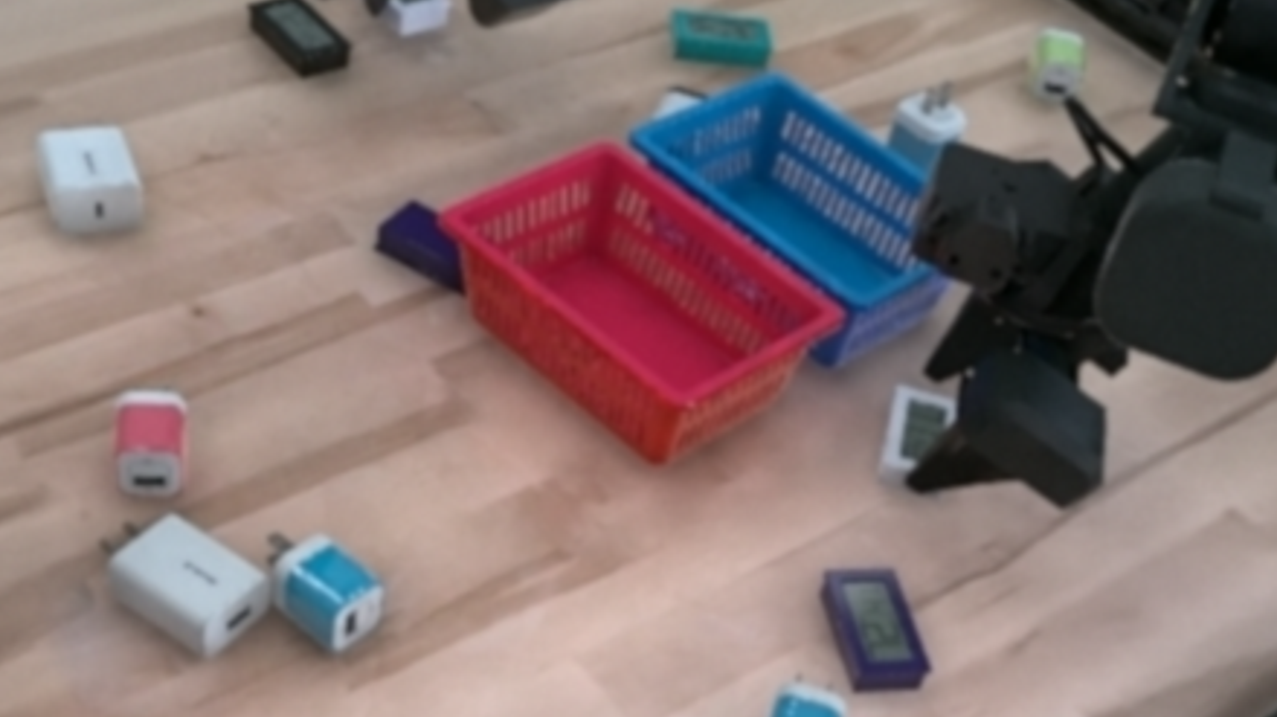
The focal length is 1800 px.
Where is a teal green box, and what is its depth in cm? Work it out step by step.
Location: (732, 30)
Endpoints: (670, 33), (771, 45)
Size in pixels = sqrt((771 - 670)^2 + (45 - 33)^2) = 102 px
Actual size: about 5.9 cm
Depth = focal length * actual size / size in pixels = 1800 * 5.9 / 102 = 104.1 cm
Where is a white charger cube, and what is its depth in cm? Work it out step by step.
Location: (201, 590)
Endpoints: (127, 544), (249, 625)
Size in pixels = sqrt((249 - 127)^2 + (625 - 544)^2) = 146 px
Actual size: about 5.6 cm
Depth = focal length * actual size / size in pixels = 1800 * 5.6 / 146 = 69.0 cm
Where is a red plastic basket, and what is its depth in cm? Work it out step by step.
Location: (686, 370)
Endpoints: (499, 186), (768, 406)
Size in pixels = sqrt((768 - 499)^2 + (406 - 186)^2) = 348 px
Actual size: about 16.1 cm
Depth = focal length * actual size / size in pixels = 1800 * 16.1 / 348 = 83.3 cm
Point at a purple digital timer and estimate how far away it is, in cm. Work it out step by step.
Location: (886, 642)
Endpoints: (836, 641), (910, 617)
Size in pixels = sqrt((910 - 836)^2 + (641 - 617)^2) = 78 px
Actual size: about 3.4 cm
Depth = focal length * actual size / size in pixels = 1800 * 3.4 / 78 = 78.5 cm
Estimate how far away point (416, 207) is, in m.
0.885
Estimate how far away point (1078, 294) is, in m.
0.736
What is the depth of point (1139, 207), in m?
0.629
